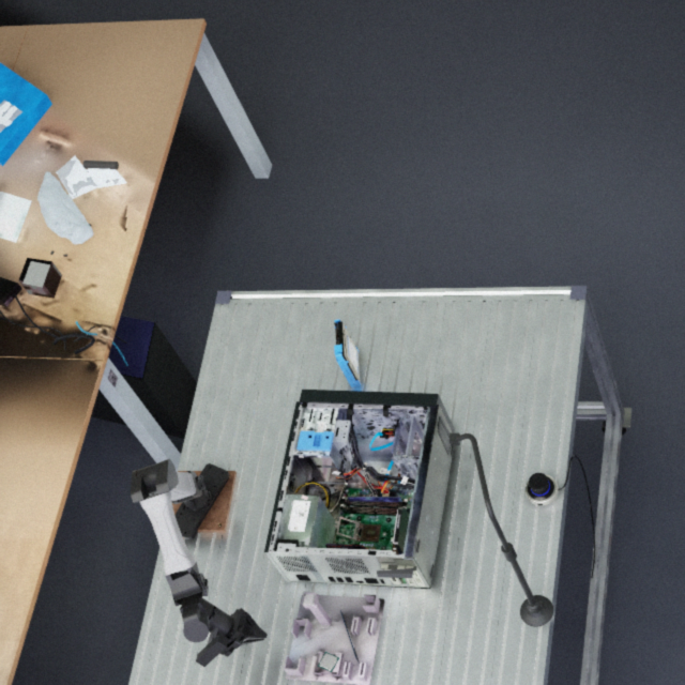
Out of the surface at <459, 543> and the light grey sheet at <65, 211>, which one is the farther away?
the light grey sheet at <65, 211>
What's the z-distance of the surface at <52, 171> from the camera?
5.26m
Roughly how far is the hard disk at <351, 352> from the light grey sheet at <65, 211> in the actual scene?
1.09m
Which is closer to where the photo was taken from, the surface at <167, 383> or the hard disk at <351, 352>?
the hard disk at <351, 352>
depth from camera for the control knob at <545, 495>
4.22m
